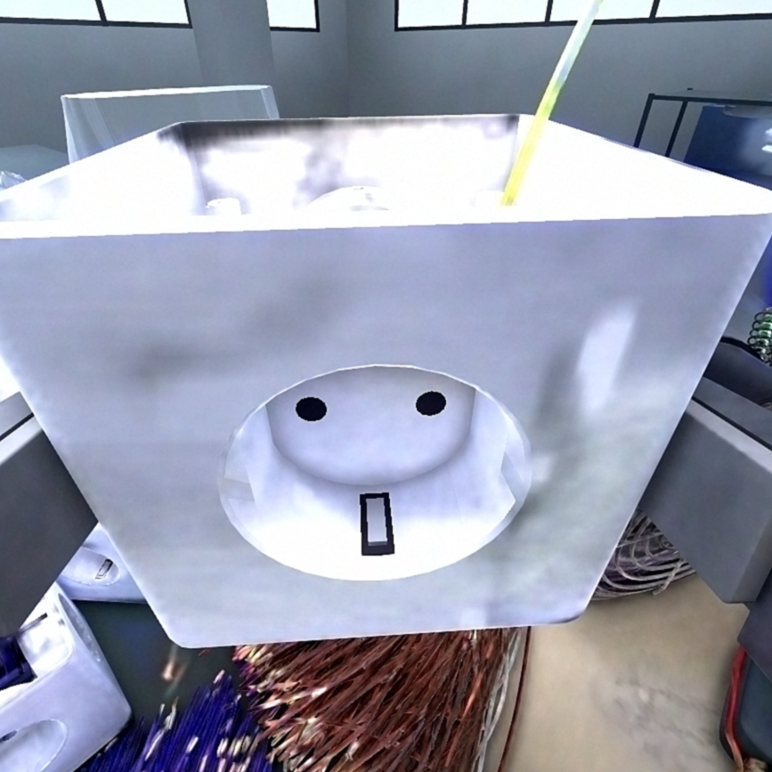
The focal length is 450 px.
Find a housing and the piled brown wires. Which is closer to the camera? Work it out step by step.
Housing: at (350, 423), depth ≈ 7.4 cm
Piled brown wires: at (459, 756), depth ≈ 21.1 cm
Comparison: 7.4 < 21.1
Answer: housing
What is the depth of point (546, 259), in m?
0.040
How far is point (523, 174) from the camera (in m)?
0.068
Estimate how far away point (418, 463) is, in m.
0.081
